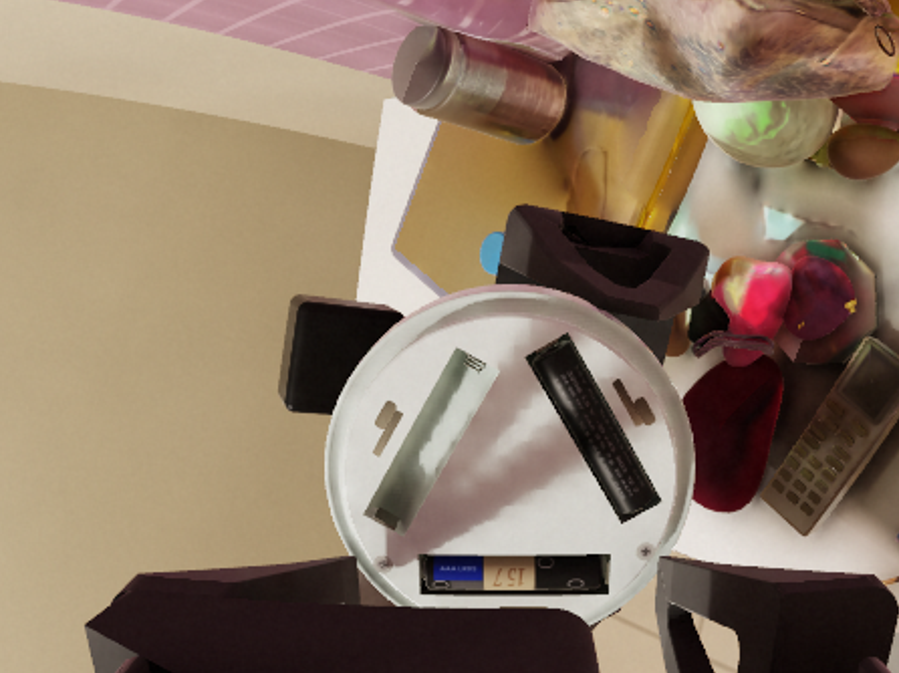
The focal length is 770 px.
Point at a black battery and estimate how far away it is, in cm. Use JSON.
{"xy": [581, 575], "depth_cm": 18.4}
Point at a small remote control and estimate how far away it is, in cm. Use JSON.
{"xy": [879, 399], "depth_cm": 44.5}
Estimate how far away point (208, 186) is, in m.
1.399
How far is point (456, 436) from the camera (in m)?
0.185
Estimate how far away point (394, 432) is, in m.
0.178
